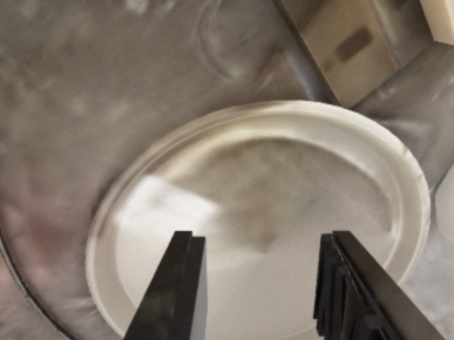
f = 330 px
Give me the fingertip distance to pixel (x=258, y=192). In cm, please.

Around 16.2 centimetres to pixel (x=258, y=192).

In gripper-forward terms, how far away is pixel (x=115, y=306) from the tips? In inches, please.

Estimated 5.8 inches.

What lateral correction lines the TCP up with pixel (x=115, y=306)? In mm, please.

About 94 millimetres left, I think.

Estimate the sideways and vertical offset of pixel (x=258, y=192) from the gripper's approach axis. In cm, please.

Go 1.3 centimetres right and 3.7 centimetres down.

